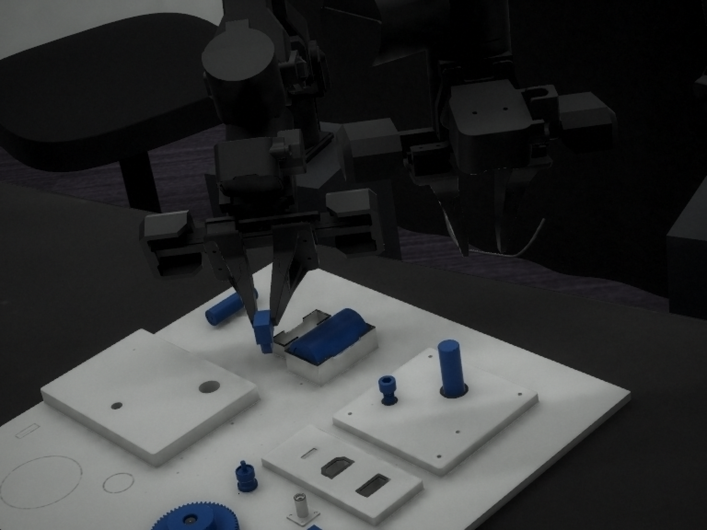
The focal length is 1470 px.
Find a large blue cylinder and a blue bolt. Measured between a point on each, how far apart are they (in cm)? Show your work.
Large blue cylinder: at (341, 332), depth ≈ 116.5 cm
Blue bolt: at (388, 383), depth ≈ 109.7 cm
Offset across the image ≈ 4.9 cm
Depth offset = 116.5 − 109.7 = 6.8 cm
Total distance = √(offset across the image² + depth offset²) = √(4.9² + 6.8²) = 8.4 cm
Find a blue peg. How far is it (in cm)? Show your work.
Pixel: (446, 350)
Edges: (447, 339), (455, 396)
Span in pixels = √((455 − 447)² + (396 − 339)²) = 58 px
Actual span ≈ 4.4 cm
Distance = focal length × actual span ÷ span in pixels = 1470 × 4.4 ÷ 58 = 111.5 cm
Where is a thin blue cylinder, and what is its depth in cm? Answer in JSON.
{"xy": [222, 309], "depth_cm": 125.2}
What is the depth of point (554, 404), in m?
1.092
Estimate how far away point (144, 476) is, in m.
1.087
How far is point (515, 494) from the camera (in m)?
1.018
